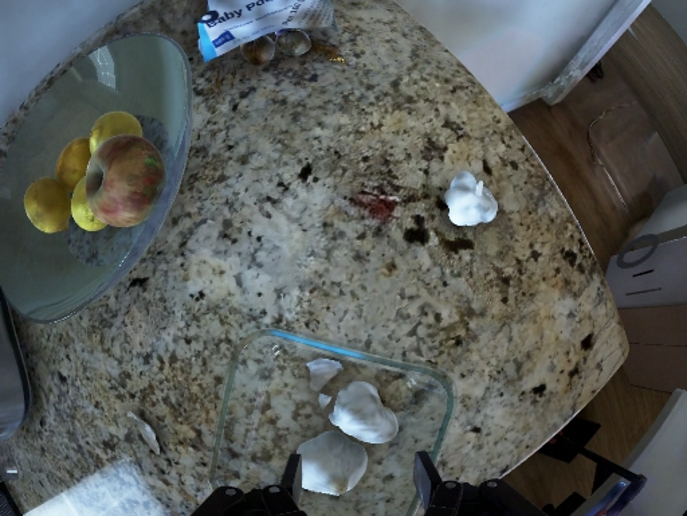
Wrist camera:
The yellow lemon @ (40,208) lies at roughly 0.20 m from the camera.
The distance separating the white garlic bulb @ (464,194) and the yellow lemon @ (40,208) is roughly 0.41 m.
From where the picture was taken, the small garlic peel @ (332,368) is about 0.25 m away.
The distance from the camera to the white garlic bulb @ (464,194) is 0.24 m.
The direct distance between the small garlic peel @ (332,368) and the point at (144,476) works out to 0.26 m.
